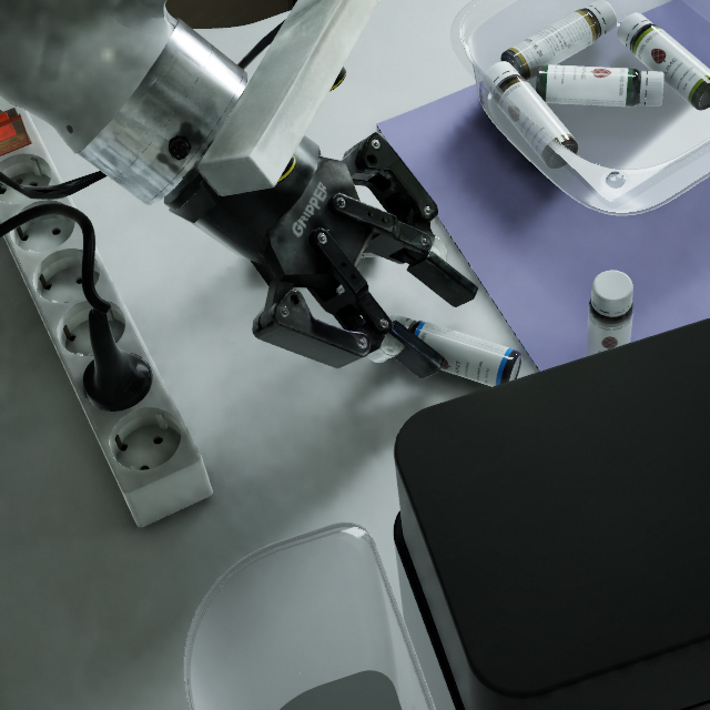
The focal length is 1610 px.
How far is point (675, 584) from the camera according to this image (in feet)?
1.694

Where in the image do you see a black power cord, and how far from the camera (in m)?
[89, 244], 0.851 m

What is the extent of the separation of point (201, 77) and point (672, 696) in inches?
16.38

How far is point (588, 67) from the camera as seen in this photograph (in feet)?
3.287

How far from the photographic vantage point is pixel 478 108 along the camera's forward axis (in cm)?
102.5

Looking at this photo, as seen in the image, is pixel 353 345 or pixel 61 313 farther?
pixel 61 313

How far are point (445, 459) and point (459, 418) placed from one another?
0.056ft

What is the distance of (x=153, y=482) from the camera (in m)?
0.848

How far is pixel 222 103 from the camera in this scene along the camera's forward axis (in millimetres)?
815

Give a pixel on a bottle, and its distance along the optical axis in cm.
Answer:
(627, 80), 99.2 cm

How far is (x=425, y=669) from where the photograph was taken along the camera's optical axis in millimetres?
632

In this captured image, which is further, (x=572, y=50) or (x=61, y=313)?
(x=572, y=50)

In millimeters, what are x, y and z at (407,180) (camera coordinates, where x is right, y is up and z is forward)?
(30, 98, 904)

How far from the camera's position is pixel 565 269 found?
949 millimetres

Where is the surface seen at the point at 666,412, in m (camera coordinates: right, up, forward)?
(0.107, -0.020, 0.551)

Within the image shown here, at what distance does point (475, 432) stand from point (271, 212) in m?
0.312

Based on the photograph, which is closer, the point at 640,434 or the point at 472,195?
the point at 640,434

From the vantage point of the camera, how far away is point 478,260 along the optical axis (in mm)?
956

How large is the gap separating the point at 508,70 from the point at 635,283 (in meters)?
0.165
